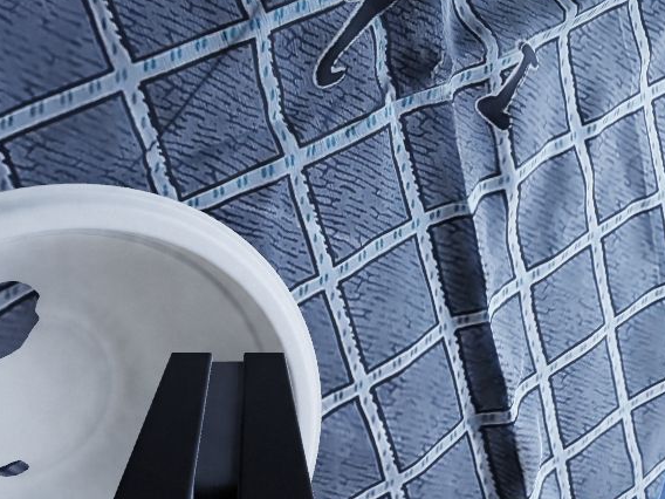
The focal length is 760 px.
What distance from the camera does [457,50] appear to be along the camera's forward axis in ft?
0.808

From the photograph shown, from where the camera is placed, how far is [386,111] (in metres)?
0.247

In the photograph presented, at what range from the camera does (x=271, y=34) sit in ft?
0.696

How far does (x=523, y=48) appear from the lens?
0.262 meters

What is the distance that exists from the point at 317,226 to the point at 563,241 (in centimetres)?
11.3

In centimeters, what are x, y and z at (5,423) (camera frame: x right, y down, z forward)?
(-9.0, 4.7, 20.8)

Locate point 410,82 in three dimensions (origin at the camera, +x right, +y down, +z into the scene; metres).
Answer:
(0.025, -0.055, 0.245)

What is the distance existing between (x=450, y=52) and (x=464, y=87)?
0.063ft

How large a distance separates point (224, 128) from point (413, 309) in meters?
0.100

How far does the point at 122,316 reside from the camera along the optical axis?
21.6 cm

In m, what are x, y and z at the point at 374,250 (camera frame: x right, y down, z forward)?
(0.013, -0.001, 0.261)

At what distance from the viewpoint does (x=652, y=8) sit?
0.302 meters

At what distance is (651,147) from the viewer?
32.2 cm

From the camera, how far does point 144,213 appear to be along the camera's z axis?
164mm

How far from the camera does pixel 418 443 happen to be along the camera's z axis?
292 millimetres
